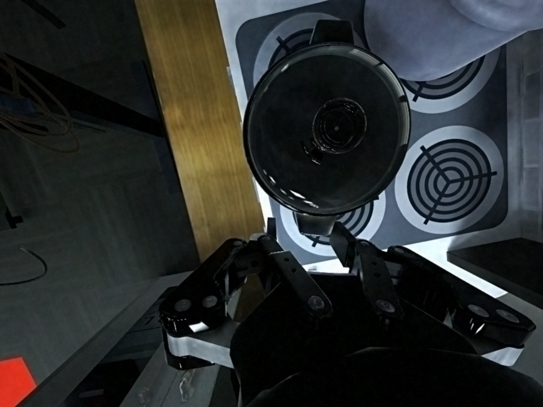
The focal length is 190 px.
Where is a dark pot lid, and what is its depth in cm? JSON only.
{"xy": [311, 128], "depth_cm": 12.2}
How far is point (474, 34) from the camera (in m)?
0.121
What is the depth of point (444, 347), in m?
0.061
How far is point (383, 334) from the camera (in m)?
0.064
